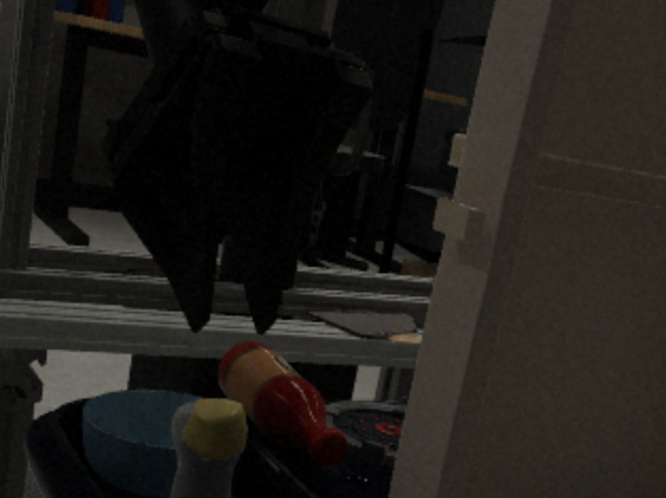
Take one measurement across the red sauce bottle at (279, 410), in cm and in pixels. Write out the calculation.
True span ≈ 3.2 cm
Edges: (260, 430), (309, 381)
Span in pixels = √((309 - 260)² + (430 - 381)²) = 69 px
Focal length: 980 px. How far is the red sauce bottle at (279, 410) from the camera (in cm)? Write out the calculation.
Depth = focal length · true span / span in pixels = 980 · 3.2 / 69 = 45.4 cm
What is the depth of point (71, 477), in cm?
37.9
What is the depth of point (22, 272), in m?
0.67
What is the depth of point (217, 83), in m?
0.39
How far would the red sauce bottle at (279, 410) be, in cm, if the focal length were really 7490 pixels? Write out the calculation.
Depth = focal length · true span / span in pixels = 7490 · 3.2 / 69 = 347.4 cm
